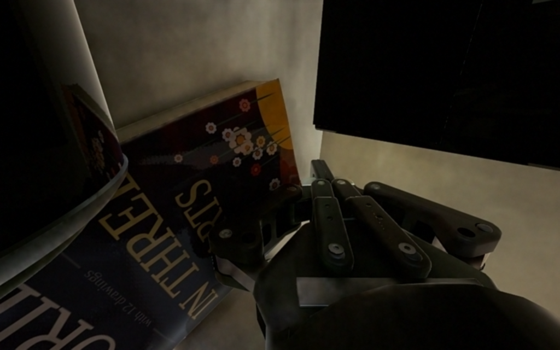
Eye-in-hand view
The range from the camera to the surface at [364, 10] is 8.8 cm.
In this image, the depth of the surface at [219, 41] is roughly 11.0 cm.
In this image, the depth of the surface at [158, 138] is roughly 7.9 cm.
